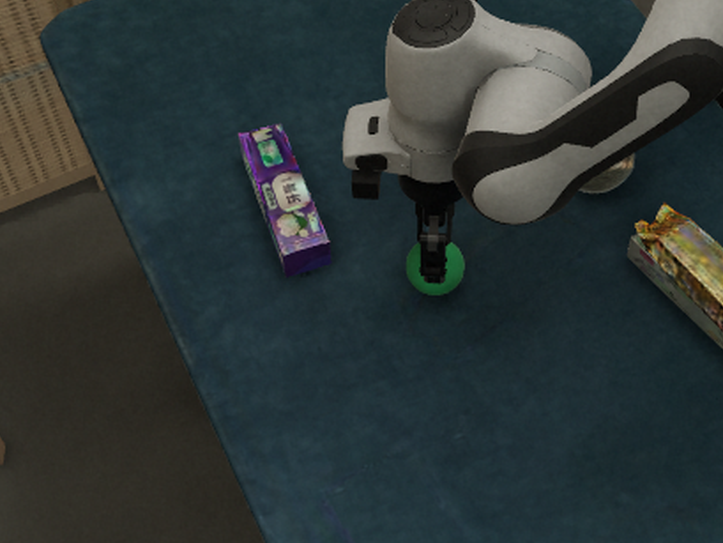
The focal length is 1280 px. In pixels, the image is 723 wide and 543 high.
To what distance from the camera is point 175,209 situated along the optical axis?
58.95 inches

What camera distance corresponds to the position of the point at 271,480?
1.301m

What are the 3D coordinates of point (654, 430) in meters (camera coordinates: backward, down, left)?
(-1.319, 0.163, -0.301)

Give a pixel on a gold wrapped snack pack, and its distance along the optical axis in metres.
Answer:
(676, 248), 1.364 metres

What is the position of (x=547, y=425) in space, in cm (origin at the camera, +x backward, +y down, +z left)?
(-132.7, 15.9, -19.2)

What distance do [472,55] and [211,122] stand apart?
22.05 inches

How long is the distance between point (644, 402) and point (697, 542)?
157mm

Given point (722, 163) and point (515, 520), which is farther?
point (722, 163)

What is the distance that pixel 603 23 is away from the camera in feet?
5.372

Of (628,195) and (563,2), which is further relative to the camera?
(563,2)

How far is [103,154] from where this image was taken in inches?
60.92

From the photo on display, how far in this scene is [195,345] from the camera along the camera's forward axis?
1393 millimetres

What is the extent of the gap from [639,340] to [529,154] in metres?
0.422

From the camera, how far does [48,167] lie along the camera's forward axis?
235.2cm

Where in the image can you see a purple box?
[283,202]

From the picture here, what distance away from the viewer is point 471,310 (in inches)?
55.40

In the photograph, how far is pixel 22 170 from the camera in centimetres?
232.7

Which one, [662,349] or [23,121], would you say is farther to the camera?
[23,121]

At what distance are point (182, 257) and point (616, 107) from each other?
634mm
